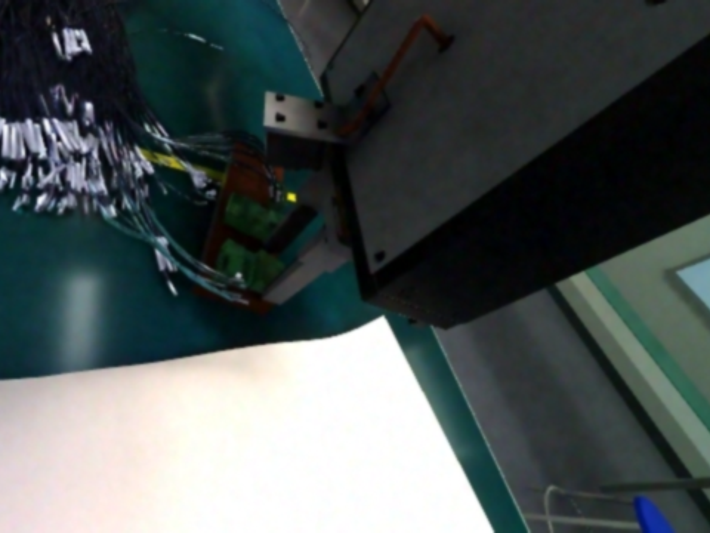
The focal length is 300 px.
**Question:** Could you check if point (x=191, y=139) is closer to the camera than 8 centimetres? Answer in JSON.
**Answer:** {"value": false}

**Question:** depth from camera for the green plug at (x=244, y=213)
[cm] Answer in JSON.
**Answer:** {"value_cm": 20.5}

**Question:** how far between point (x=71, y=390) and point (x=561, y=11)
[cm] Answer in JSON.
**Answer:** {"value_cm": 16.5}

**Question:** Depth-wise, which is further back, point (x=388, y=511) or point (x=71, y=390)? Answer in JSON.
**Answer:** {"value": "point (x=388, y=511)"}

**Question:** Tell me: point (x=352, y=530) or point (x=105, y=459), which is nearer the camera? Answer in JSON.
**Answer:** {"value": "point (x=105, y=459)"}

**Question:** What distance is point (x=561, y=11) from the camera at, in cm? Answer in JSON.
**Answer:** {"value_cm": 7.1}

